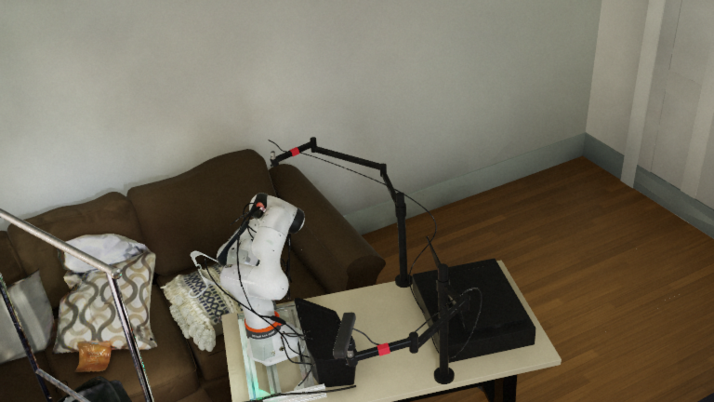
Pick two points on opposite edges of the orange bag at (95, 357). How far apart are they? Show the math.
True size ~ 12.9 cm
Edge pixels: (79, 357), (109, 357)
Size in the image = 109 - 79 = 30 px
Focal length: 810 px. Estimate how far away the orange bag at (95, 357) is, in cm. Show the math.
Depth = focal length * true size / size in the image = 810 * 12.9 / 30 = 348.3 cm
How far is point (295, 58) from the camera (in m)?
4.19
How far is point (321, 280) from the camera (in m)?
3.97
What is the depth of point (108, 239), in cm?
372.2
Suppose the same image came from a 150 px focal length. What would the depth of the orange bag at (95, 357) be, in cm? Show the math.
Depth = focal length * true size / size in the image = 150 * 12.9 / 30 = 64.5 cm
